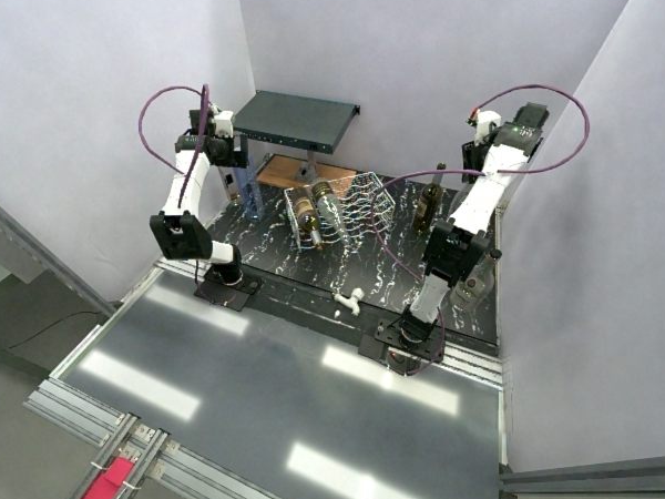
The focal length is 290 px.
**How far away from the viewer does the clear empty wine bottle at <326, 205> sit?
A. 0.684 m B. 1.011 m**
B

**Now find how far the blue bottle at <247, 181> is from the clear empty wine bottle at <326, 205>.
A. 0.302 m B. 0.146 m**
A

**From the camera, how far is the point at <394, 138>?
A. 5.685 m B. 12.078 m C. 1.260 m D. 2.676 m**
C

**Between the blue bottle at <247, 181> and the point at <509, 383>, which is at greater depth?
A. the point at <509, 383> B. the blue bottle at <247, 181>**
B

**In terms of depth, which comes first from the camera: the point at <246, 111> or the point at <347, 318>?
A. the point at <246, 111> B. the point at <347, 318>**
B

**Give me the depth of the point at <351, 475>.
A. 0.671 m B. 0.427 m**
A

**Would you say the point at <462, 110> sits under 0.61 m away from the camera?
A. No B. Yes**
A

